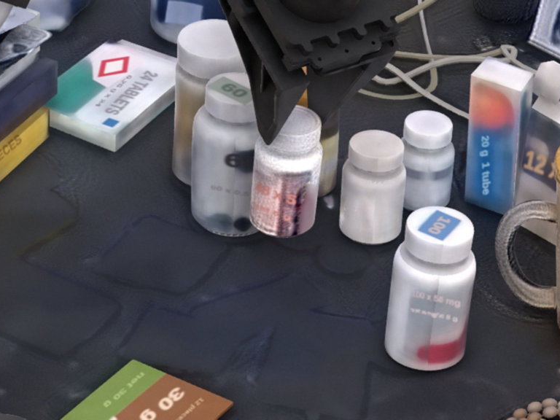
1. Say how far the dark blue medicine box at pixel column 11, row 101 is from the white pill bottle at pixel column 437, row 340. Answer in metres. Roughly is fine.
about 0.3 m
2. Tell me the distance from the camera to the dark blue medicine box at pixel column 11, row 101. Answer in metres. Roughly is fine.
about 1.9 m
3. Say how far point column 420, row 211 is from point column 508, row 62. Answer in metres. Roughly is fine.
about 0.4 m
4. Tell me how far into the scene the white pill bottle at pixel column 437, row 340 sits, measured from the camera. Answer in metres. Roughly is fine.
about 1.8 m
